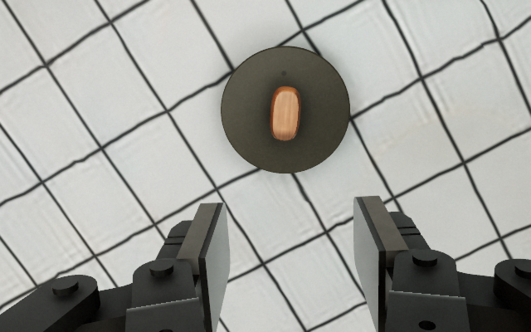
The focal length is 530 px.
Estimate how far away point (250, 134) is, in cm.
25.0
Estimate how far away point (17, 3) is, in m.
0.248
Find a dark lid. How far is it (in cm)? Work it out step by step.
Location: (301, 120)
Endpoints: (220, 109), (349, 109)
Size in the image = 349 - 220 = 129 px
True size ~ 6.0 cm
Distance from the camera = focal length * true size / size in the image = 530 * 6.0 / 129 = 24.7 cm
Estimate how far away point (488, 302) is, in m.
0.102
